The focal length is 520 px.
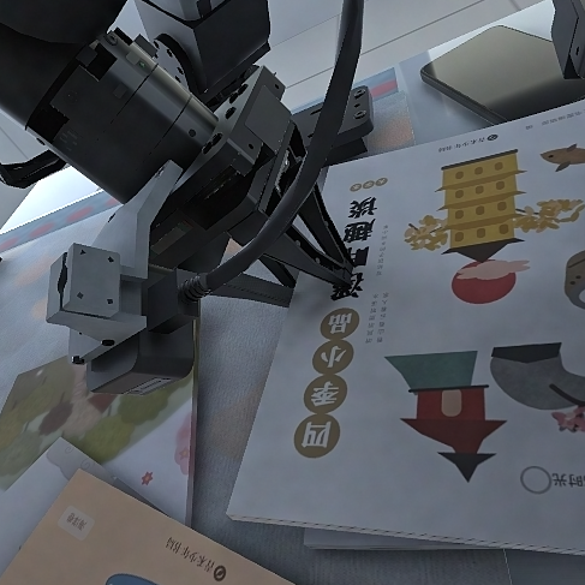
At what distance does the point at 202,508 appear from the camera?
0.835 feet

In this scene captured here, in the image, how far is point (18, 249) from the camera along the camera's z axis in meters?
0.618

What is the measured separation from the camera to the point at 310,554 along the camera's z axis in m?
0.217

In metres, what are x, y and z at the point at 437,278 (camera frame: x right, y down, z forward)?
(0.066, -0.007, 0.242)

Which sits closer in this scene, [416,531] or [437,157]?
[416,531]

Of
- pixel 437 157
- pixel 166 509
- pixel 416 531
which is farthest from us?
pixel 437 157

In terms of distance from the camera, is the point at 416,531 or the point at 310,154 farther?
the point at 416,531

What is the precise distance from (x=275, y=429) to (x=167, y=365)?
0.061 metres

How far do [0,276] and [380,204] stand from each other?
0.476m

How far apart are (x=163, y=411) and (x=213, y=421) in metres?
0.032

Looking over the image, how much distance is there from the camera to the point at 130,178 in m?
0.206

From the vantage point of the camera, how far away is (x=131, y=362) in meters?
0.176

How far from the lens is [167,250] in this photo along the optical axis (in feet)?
0.742

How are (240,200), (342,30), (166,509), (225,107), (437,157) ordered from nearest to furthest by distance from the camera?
(342,30)
(240,200)
(225,107)
(166,509)
(437,157)

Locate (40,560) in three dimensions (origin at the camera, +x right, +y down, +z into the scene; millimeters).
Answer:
(-116, 122, 241)

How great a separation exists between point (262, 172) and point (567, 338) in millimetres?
130

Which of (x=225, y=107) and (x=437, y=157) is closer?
(x=225, y=107)

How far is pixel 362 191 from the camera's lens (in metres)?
0.316

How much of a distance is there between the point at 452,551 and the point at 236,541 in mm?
93

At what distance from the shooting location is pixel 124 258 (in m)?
0.179

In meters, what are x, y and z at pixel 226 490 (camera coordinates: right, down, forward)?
(-0.032, 0.095, 0.255)

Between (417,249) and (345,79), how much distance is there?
141mm

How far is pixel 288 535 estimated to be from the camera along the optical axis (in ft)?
0.744
